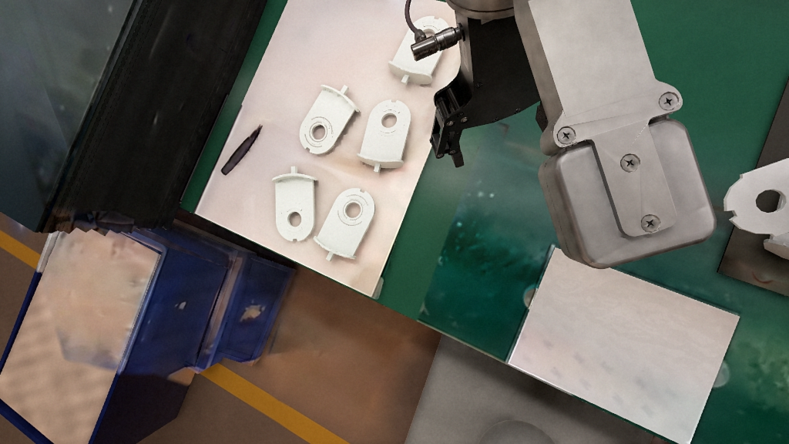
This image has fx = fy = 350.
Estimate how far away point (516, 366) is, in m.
0.38
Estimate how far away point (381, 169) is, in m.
0.44
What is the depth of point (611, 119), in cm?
11.1
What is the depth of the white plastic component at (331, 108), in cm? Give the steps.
True span ≈ 9.7 cm
Edge pixels: (304, 148), (347, 87)
Span in the image = √((347 − 304)² + (148 − 87)²) = 75 px
Depth = focal length × true span / span in the image = 350 × 9.7 / 75 = 45.3 cm
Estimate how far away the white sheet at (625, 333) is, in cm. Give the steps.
True span ≈ 13.5 cm
Edge pixels: (597, 405), (646, 281)
Span in the image = √((646 − 597)² + (405 − 281)²) = 133 px
Depth = focal length × true span / span in the image = 350 × 13.5 / 133 = 35.5 cm
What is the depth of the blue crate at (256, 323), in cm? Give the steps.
True span ≈ 36.7 cm
Edge pixels: (239, 362), (273, 261)
Span in the image = √((273 − 239)² + (362 − 261)²) = 107 px
Depth = focal length × true span / span in the image = 350 × 36.7 / 107 = 120.0 cm
